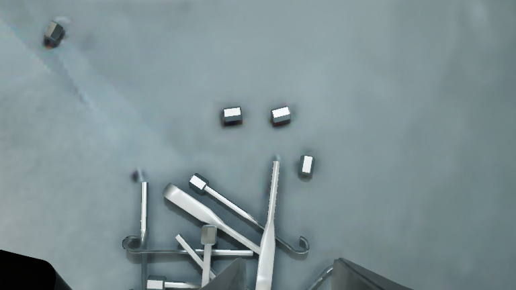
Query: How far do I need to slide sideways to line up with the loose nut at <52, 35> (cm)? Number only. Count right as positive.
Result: -17.5
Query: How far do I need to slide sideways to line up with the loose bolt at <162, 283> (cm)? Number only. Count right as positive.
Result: -7.7
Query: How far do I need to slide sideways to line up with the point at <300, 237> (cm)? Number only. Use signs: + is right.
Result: 2.2
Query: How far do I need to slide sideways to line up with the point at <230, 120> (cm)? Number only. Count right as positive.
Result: -3.0
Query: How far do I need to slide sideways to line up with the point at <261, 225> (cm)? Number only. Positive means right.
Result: -0.6
